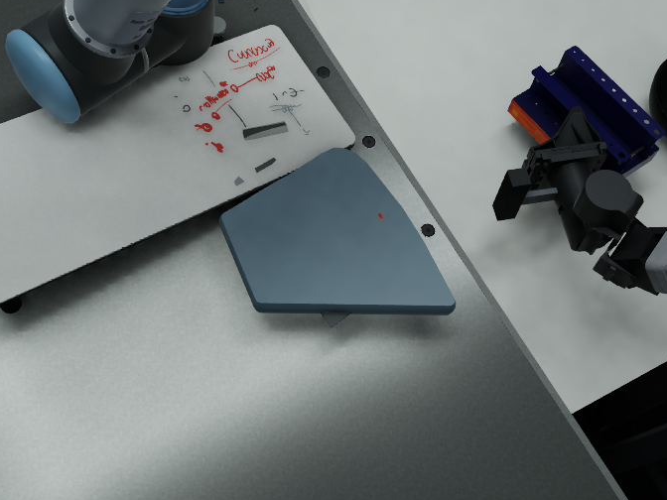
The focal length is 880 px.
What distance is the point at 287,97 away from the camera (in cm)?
106.4

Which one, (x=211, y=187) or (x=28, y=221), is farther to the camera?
(x=211, y=187)

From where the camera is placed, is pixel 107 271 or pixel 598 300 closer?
pixel 107 271

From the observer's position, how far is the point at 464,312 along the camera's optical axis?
101.2 cm

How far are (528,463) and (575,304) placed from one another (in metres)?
0.36

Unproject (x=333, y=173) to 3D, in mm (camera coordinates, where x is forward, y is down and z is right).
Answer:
(1010, -89, 1)

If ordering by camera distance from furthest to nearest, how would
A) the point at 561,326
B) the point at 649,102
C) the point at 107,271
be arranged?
1. the point at 649,102
2. the point at 561,326
3. the point at 107,271

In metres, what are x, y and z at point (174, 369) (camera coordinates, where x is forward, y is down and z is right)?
(0.944, 0.129, -0.172)

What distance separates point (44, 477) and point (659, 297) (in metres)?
0.88

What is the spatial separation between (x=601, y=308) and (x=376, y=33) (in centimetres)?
54.5

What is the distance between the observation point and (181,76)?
104.2cm

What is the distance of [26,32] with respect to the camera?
3.037ft

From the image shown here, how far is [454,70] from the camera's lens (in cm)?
137.6

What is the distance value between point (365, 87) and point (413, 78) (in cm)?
7.8

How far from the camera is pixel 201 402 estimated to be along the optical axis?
36.80 inches

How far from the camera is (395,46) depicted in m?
1.38

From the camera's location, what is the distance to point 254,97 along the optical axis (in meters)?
1.05
